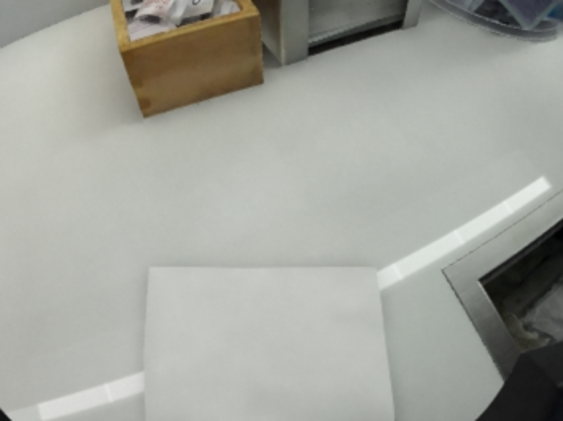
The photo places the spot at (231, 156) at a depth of 25.0cm.
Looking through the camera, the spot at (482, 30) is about 32.5cm away.
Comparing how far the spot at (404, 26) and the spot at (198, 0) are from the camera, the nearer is the spot at (198, 0).
